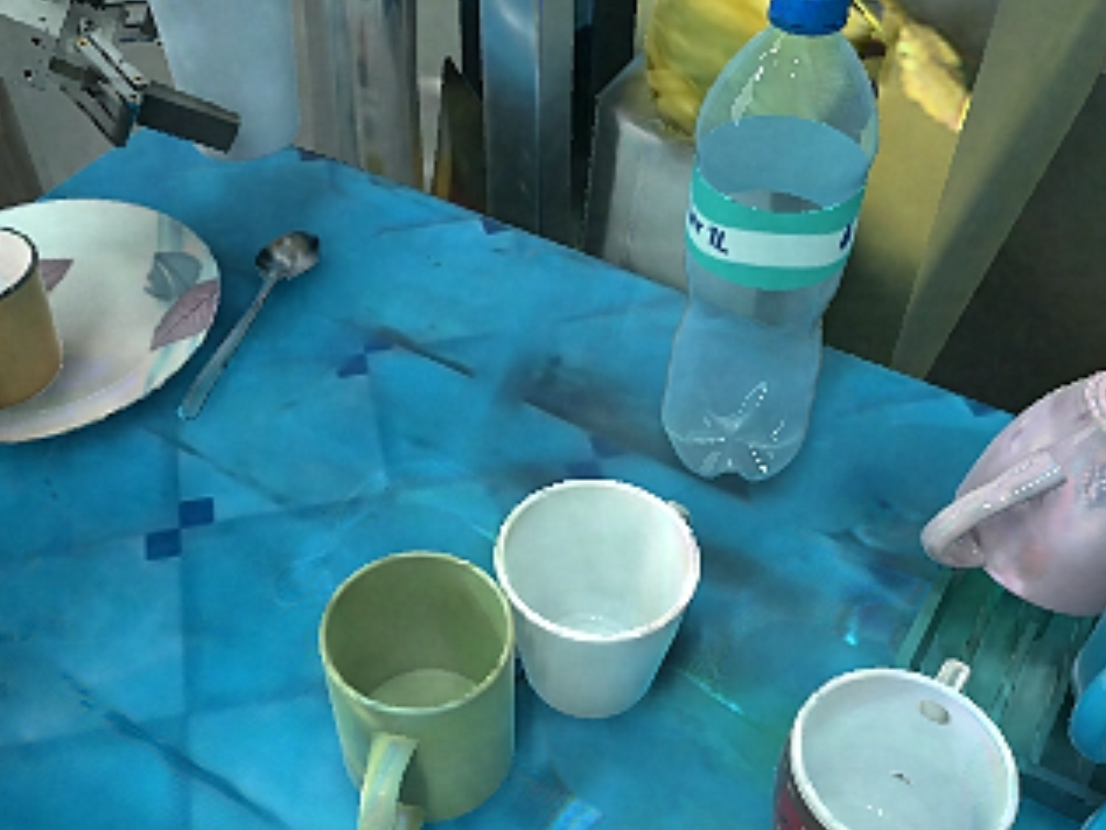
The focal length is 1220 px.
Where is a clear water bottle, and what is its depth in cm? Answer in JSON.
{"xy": [771, 152], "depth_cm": 50.9}
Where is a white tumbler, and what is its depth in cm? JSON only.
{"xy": [232, 8], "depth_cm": 69.0}
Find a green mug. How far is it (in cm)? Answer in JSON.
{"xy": [397, 635], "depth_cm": 56.8}
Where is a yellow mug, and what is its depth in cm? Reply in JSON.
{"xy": [5, 306], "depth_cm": 67.9}
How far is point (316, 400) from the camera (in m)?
0.734
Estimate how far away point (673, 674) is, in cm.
59.2
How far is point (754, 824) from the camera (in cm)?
53.8
